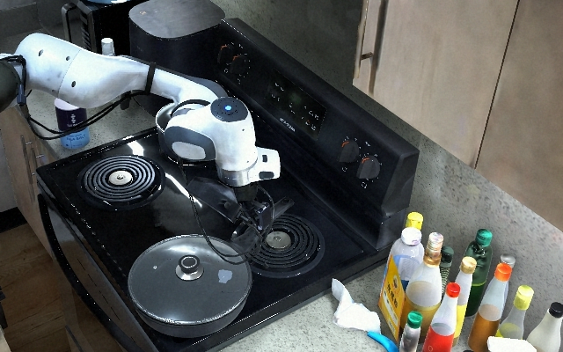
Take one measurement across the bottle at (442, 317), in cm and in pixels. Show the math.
Actual span ≈ 4.7 cm
Opposite edges: (433, 315), (456, 322)
Span in the image = sqrt((456 - 433)^2 + (322 - 315)^2) = 24 px
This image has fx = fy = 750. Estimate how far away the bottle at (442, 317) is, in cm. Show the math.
Distance from the camera = focal length * actual span / span in the image = 750 * 4.7 / 24 = 146.9 cm
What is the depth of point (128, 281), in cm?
161.4
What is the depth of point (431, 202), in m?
1.795
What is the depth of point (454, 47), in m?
1.160
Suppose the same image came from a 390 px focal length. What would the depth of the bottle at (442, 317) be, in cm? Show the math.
Distance from the camera = focal length * actual span / span in the image = 390 * 4.7 / 24 = 76.4 cm
